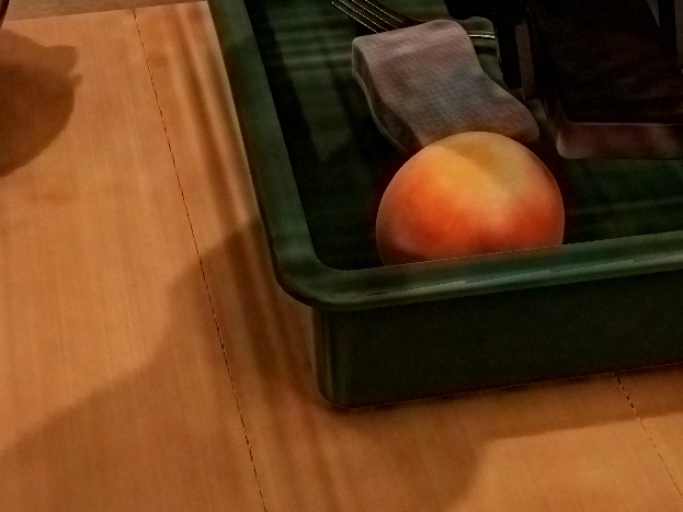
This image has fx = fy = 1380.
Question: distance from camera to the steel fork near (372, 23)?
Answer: Around 0.736 m

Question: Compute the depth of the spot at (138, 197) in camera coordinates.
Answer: Around 0.635 m

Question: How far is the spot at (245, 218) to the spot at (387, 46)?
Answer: Around 0.127 m

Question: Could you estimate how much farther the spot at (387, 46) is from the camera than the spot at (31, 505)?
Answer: Around 0.191 m

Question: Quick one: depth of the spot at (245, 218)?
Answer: Around 0.624 m

